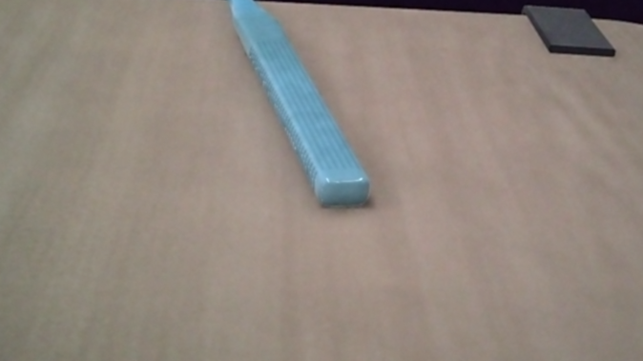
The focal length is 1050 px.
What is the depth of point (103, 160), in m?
0.229
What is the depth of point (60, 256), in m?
0.193
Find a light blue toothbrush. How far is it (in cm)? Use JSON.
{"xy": [301, 112], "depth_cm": 24.5}
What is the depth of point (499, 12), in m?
1.221
